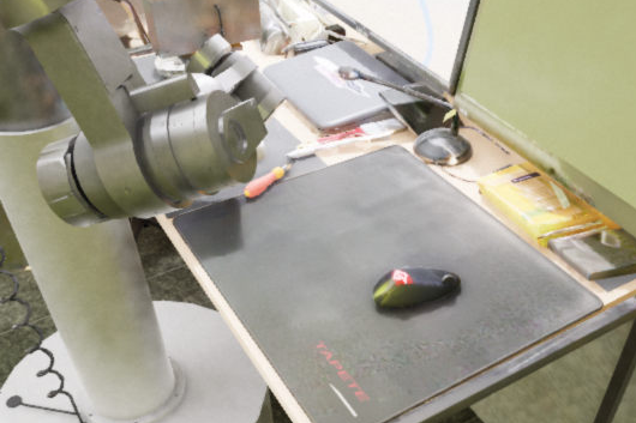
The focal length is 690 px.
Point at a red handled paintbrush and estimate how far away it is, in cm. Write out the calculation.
Location: (385, 125)
Edges: (296, 146), (404, 124)
Size in the image = √((404 − 296)² + (146 − 124)²) = 110 px
Physical size ≈ 19.3 cm
Distance from the camera = focal length × physical size / size in the image = 690 × 19.3 / 110 = 121.1 cm
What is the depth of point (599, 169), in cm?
86.3
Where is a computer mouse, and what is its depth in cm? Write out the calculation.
Location: (438, 284)
Edges: (373, 289), (460, 282)
Size in the image = √((460 − 373)² + (289 − 282)²) = 87 px
Physical size ≈ 11.4 cm
Distance from the camera = focal length × physical size / size in the image = 690 × 11.4 / 87 = 90.4 cm
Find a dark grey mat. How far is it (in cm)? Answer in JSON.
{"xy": [352, 348], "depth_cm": 81.3}
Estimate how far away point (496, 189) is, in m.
1.012
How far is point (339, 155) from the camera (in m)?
1.122
